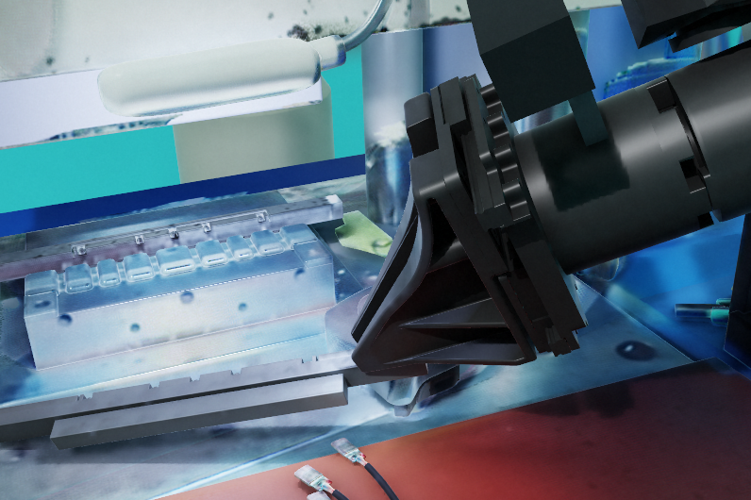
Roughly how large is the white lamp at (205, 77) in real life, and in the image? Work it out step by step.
Real size: about 9.2 cm
Opposite edges: (100, 95), (346, 55)
Size in pixels = sqrt((346 - 100)^2 + (95 - 55)^2) = 249 px
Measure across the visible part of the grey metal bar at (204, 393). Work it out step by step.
Real size: about 2.5 cm
Opposite edges: (201, 374), (209, 426)
Size in pixels = sqrt((209 - 201)^2 + (426 - 374)^2) = 53 px
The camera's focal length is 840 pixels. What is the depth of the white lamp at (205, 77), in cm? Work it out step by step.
Distance = focal length * real size / size in pixels = 840 * 9.2 / 249 = 31.0 cm
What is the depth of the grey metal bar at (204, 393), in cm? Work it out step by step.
Distance = focal length * real size / size in pixels = 840 * 2.5 / 53 = 39.6 cm
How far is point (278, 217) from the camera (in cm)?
53.2
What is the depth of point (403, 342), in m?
0.362
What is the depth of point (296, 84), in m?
0.313
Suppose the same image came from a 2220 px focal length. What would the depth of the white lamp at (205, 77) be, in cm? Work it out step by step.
Distance = focal length * real size / size in pixels = 2220 * 9.2 / 249 = 82.0 cm
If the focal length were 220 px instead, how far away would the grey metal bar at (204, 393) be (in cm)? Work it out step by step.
Distance = focal length * real size / size in pixels = 220 * 2.5 / 53 = 10.4 cm
